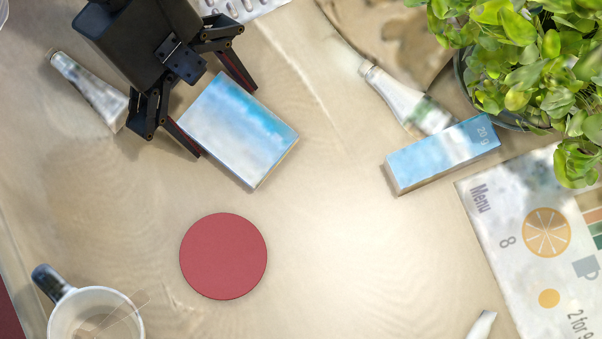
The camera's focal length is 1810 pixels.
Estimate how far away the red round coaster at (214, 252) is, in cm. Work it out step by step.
True size ≈ 8.9 cm
Opposite edges: (203, 295), (242, 217)
Size in the image = √((242 − 203)² + (295 − 217)²) = 87 px
Depth = focal length × true size / size in the image = 1810 × 8.9 / 87 = 185.2 cm
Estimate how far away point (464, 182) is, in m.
1.855
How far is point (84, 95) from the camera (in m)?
1.844
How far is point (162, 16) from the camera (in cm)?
169.8
